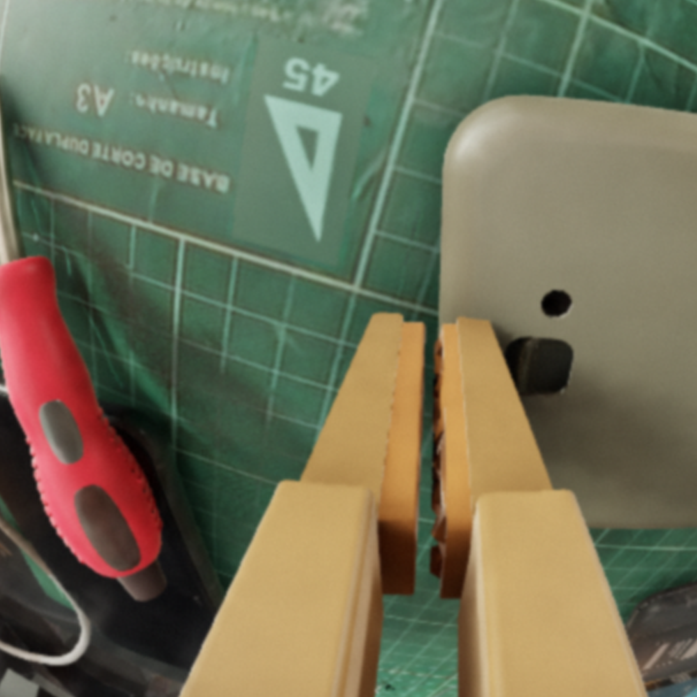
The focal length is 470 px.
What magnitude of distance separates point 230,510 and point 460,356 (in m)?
0.079

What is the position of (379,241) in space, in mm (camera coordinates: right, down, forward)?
(5, -16, 69)

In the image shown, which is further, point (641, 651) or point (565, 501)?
point (641, 651)

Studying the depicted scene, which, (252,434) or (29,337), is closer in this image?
(29,337)

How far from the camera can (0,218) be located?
67 mm

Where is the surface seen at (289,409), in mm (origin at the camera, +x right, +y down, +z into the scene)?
(-11, 12, 88)

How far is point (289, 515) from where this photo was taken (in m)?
0.031

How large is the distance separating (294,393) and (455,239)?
43 mm

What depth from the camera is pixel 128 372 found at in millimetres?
92

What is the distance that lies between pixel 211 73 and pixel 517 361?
0.206 ft

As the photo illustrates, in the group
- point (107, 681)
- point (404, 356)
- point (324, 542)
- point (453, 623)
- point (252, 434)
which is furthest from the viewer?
point (107, 681)

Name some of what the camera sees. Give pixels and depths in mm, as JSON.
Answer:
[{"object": "red screwdriver", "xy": [121, 528], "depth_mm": 76}]

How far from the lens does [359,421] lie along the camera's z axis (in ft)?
0.150

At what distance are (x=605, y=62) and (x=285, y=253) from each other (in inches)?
2.21

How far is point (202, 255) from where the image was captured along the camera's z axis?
75 mm

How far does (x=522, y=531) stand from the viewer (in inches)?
1.10

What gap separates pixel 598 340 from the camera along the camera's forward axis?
0.190 ft

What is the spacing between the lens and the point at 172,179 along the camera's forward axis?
6.9 centimetres
